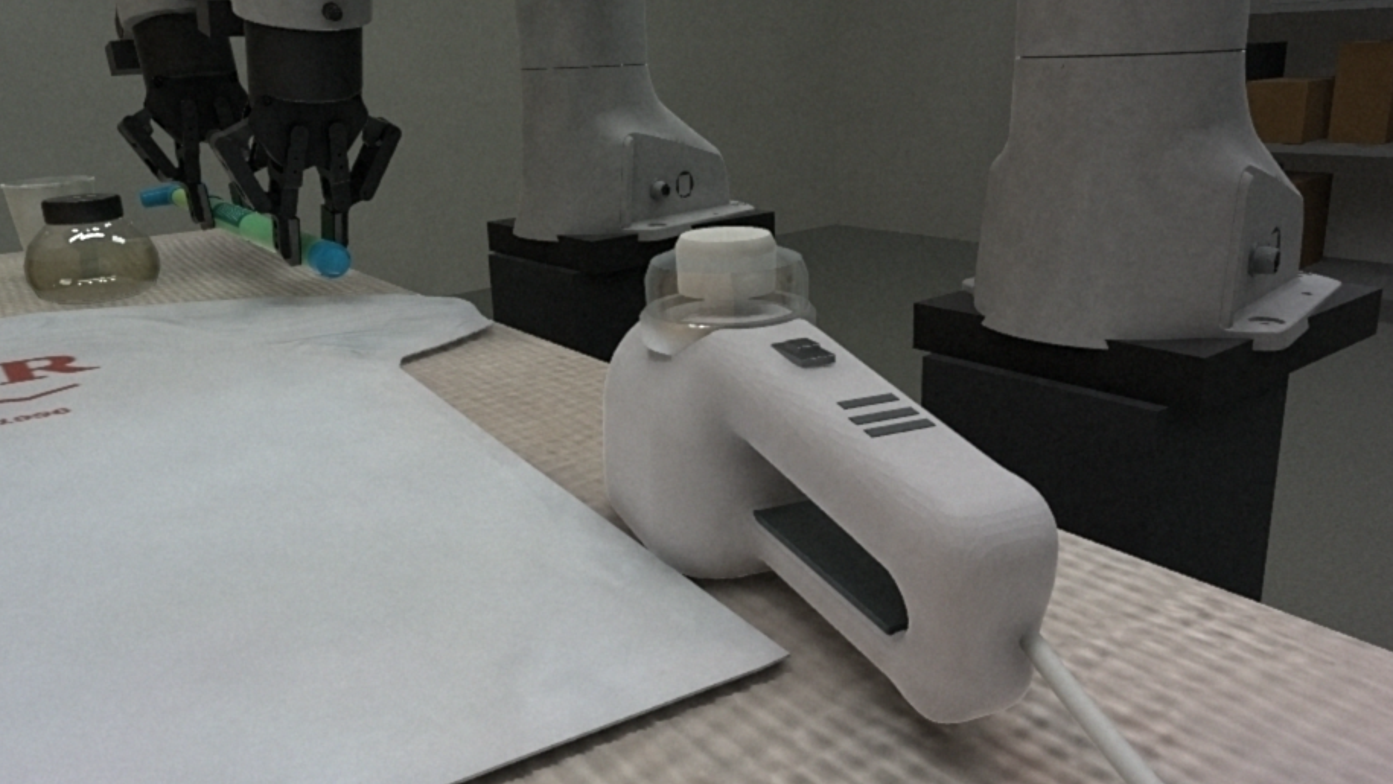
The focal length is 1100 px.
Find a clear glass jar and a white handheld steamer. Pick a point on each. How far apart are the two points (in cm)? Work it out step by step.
Clear glass jar: at (67, 262), depth ≈ 82.2 cm
White handheld steamer: at (867, 542), depth ≈ 27.3 cm
Gap in the image plane ≈ 51.6 cm
Depth gap = 82.2 − 27.3 = 54.9 cm
Straight-line distance = √(gap in the image plane² + depth gap²) = √(51.6² + 54.9²) = 75.3 cm
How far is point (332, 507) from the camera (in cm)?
42.6
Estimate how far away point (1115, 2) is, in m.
0.52
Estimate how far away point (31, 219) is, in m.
0.92
